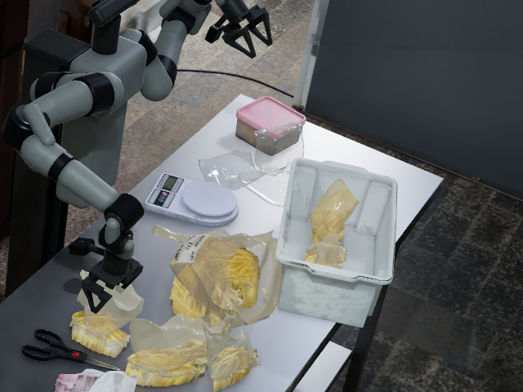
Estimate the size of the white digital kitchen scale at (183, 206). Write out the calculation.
Actual size ≈ 22.6 cm
Edges: (152, 190), (238, 212)
Apparent size = sqrt((238 - 152)^2 + (212 - 190)^2) = 89 px
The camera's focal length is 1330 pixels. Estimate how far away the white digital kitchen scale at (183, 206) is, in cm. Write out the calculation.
Depth = focal length * actual size / apparent size = 1330 * 22.6 / 89 = 337.7 cm
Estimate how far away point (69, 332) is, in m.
2.913
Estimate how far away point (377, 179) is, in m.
3.349
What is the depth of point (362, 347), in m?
3.988
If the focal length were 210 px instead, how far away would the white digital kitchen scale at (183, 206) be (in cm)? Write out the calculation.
Depth = focal length * actual size / apparent size = 210 * 22.6 / 89 = 53.3 cm
